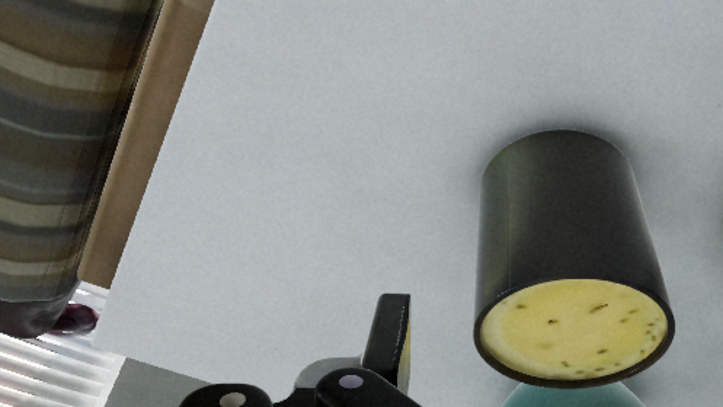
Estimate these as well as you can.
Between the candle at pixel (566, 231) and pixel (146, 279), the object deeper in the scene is pixel (146, 279).
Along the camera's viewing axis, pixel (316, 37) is 0.320 m out.
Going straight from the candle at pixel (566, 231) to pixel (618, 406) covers 0.224 m.
